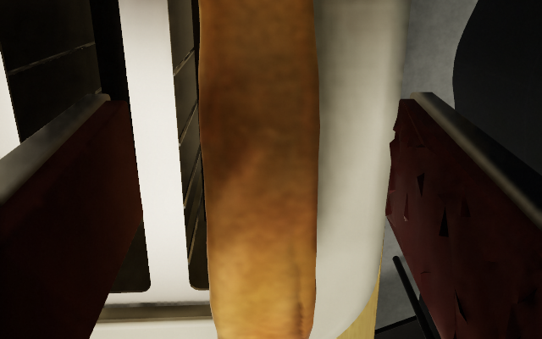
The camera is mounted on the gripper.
Can you tell me whether the surface at (327,327) or the surface at (291,8) is closer to the camera?

surface at (291,8)

Distance from camera to the surface at (107,271): does it exceed 10 centimeters?

No.

Can you tell if the surface at (229,266) is more than 3 centimeters away from the camera?

Yes.

Please tell me whether the surface at (5,87) or the surface at (207,97) is farther from the camera.

surface at (5,87)

What's the depth to the surface at (119,144)? I need it in cm. Roughly is fine. Just the number.

7

Not the pixel distance, the real one: how far is the surface at (327,327) from the surface at (107,271)? I need it in cm. Roughly is fine. Just the number.

9

